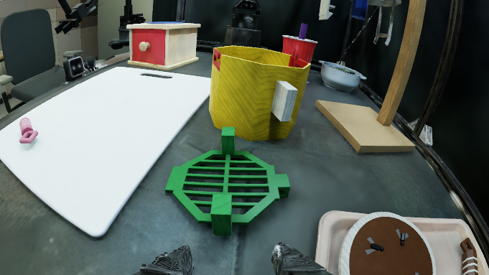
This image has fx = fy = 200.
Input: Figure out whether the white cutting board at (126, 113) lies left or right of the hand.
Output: Left
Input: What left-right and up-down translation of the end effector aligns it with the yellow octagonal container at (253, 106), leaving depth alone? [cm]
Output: 1.9cm to the right and 5.9cm up
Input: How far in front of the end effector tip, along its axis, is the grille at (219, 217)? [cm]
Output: 2.6cm
